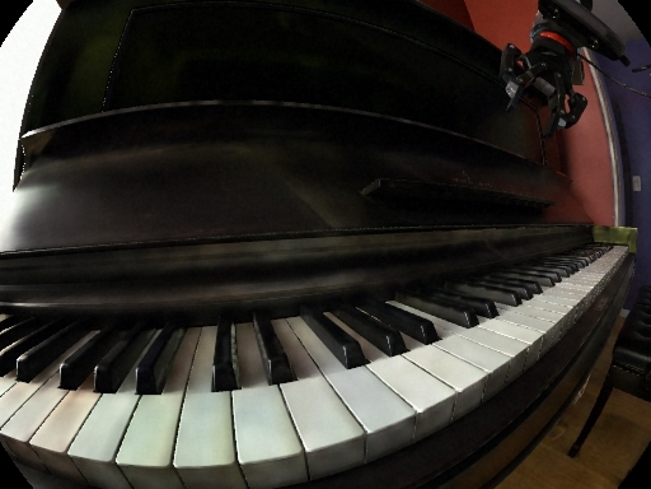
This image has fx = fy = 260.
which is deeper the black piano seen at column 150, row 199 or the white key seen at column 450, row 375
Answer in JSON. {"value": "black piano"}
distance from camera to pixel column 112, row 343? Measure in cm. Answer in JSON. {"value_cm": 13.5}
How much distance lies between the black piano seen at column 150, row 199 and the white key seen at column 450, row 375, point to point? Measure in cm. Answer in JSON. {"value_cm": 26.4}
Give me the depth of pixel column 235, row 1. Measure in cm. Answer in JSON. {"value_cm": 29.2}
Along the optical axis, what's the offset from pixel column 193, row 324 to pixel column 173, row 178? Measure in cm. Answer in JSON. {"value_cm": 3.9}
